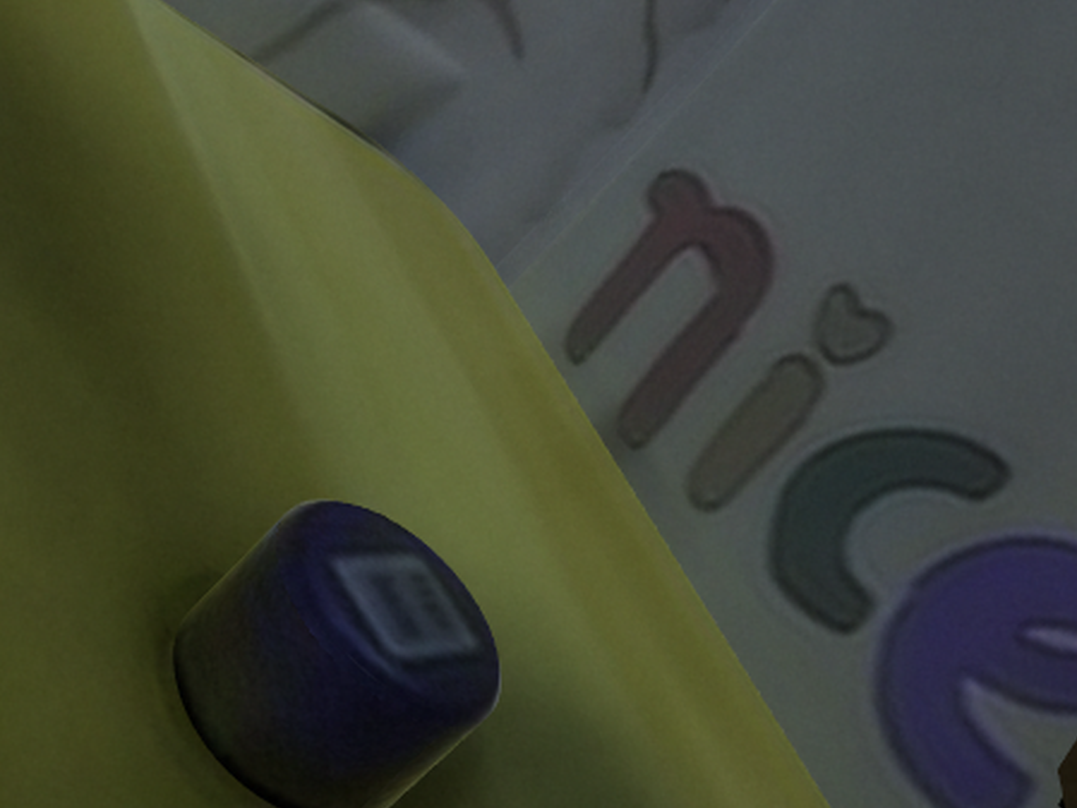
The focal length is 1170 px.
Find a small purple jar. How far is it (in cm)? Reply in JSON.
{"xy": [262, 677], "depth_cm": 12.7}
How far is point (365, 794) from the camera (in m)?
0.134
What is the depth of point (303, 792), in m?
0.131
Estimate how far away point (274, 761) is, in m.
0.129
